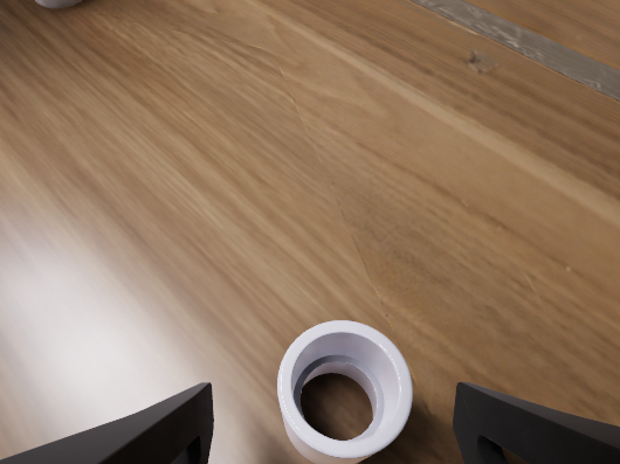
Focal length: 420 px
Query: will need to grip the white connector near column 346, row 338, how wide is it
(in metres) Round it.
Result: Around 0.03 metres
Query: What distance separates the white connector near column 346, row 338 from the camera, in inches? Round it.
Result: Around 4 inches
